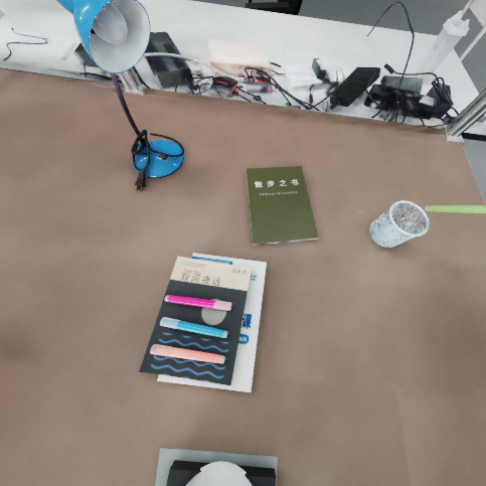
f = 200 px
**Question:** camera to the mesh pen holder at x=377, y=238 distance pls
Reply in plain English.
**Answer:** 51.1 cm from the camera.

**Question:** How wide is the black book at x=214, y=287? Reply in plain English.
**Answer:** 16.2 cm, roughly.

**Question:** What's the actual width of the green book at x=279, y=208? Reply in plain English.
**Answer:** Approximately 17.3 cm.

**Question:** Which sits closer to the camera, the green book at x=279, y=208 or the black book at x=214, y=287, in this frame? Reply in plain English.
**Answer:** It looks like the black book is nearer.

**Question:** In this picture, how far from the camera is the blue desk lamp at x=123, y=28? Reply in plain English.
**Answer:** Roughly 30.4 cm from the viewpoint.

